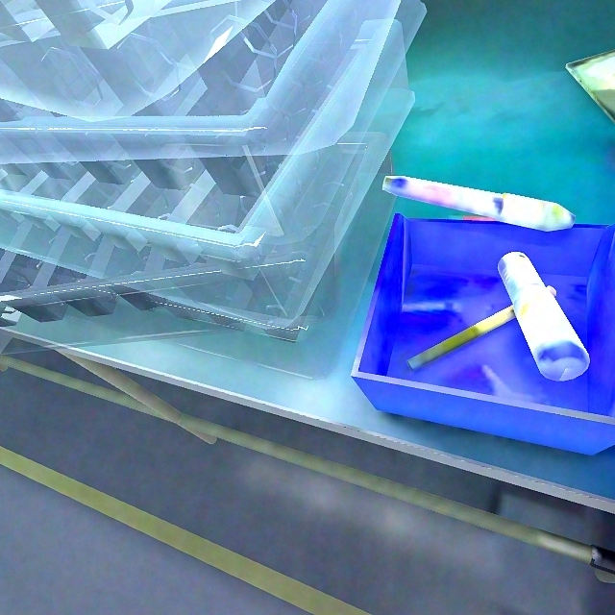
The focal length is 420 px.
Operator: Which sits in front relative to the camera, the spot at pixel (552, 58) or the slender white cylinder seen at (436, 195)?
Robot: The closer one is the slender white cylinder seen at (436, 195).
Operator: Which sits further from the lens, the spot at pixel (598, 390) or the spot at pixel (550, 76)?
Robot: I think the spot at pixel (550, 76).
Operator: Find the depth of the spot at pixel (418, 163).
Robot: 366mm.
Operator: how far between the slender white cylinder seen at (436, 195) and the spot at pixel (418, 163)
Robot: That's roughly 114mm.
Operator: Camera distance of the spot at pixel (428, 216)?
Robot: It's about 331mm away.
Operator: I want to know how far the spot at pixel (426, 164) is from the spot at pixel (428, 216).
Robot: About 61mm apart.
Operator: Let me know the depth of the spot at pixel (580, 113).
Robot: Around 347mm.
